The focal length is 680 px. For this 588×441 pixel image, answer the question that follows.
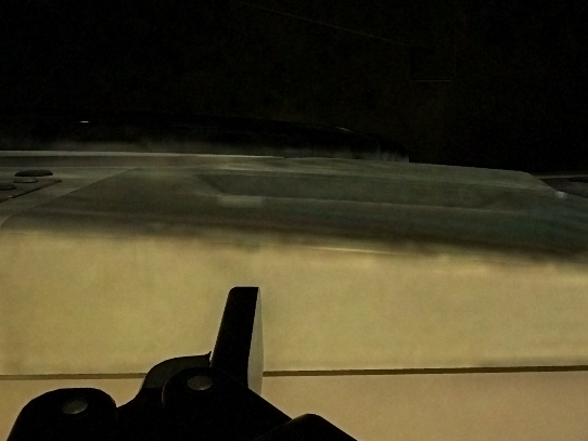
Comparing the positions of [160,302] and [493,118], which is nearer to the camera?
[160,302]

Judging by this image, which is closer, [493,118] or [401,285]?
[401,285]

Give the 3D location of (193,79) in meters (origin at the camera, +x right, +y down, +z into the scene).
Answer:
(-0.174, -0.244, 1.182)

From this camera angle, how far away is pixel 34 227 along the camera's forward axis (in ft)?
0.622

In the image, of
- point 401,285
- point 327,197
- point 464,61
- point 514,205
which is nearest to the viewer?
point 401,285

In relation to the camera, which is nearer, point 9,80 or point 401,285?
point 401,285

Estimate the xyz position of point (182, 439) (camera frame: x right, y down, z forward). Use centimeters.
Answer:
(-1.7, 3.4, 10.4)

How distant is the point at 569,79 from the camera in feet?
3.850

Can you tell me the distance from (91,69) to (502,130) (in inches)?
28.47

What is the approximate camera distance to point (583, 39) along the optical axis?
3.831 ft

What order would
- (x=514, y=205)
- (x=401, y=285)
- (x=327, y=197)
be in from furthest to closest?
1. (x=327, y=197)
2. (x=514, y=205)
3. (x=401, y=285)

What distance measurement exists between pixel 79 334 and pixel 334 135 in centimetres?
25.8

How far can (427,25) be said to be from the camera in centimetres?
108.0

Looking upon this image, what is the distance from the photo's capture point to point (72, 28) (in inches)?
46.37

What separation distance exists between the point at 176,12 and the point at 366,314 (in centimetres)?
108.2

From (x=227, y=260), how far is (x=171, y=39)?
106.0 centimetres

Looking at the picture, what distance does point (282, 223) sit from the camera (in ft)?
0.660

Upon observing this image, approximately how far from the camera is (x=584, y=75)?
3.847 ft

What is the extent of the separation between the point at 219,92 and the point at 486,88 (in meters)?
0.465

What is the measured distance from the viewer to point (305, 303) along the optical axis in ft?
0.612

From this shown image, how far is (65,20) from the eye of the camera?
1.177 metres

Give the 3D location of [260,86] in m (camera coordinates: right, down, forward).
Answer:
(-0.057, -0.234, 1.182)

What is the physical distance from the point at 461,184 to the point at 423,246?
0.493 feet
